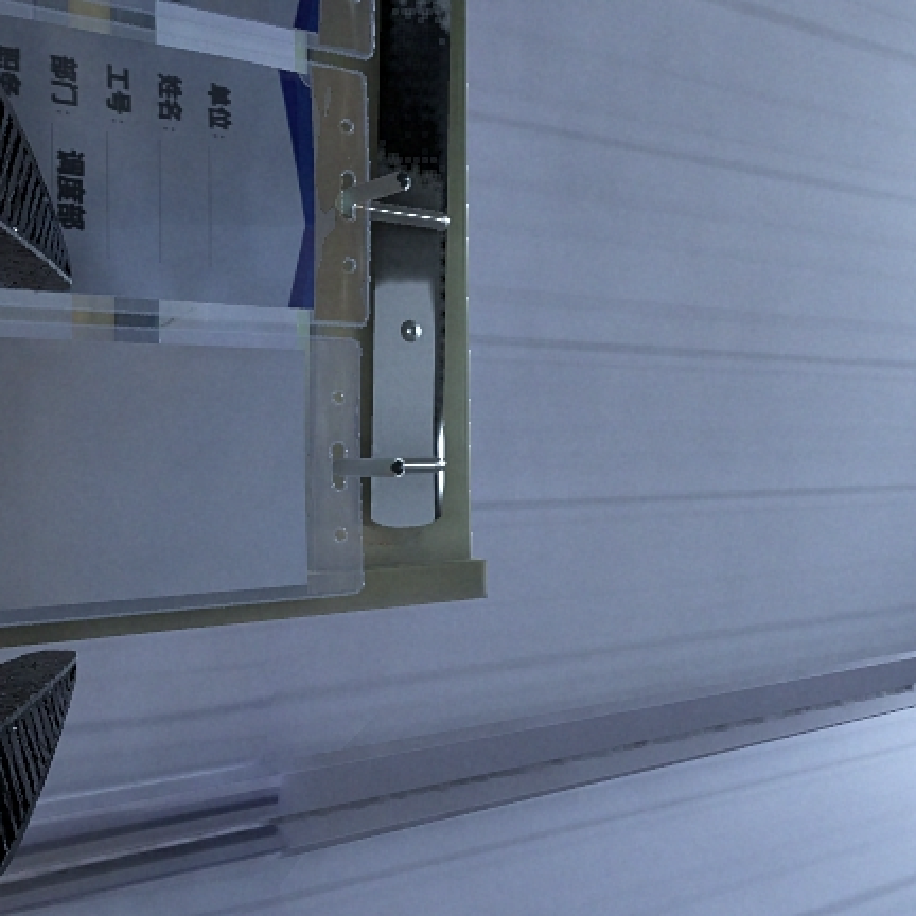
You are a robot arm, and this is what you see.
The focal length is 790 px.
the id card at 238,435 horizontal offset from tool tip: Right: 3.3 cm
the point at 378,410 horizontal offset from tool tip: Right: 6.8 cm
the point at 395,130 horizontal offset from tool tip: Right: 7.4 cm
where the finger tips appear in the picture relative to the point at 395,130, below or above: Below
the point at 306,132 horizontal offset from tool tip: Right: 5.1 cm
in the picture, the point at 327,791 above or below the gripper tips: Below
